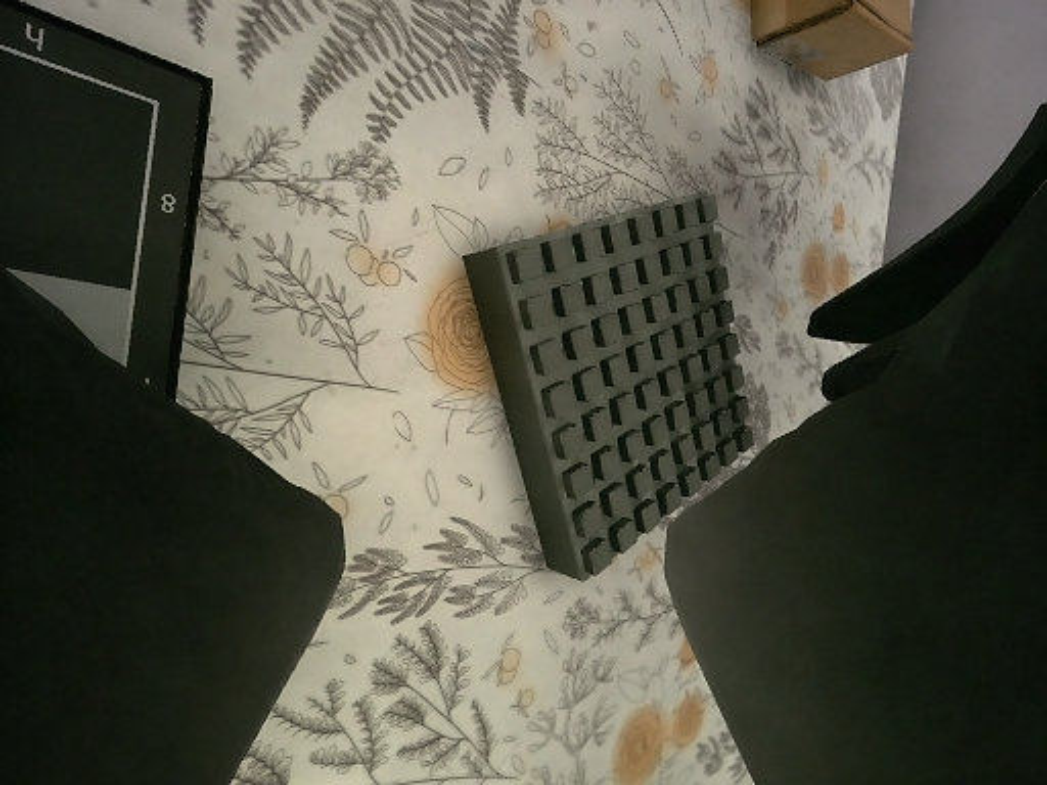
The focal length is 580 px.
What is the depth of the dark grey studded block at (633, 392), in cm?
24.2
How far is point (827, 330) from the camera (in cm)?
27.4
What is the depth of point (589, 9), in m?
0.242
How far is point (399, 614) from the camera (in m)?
0.195
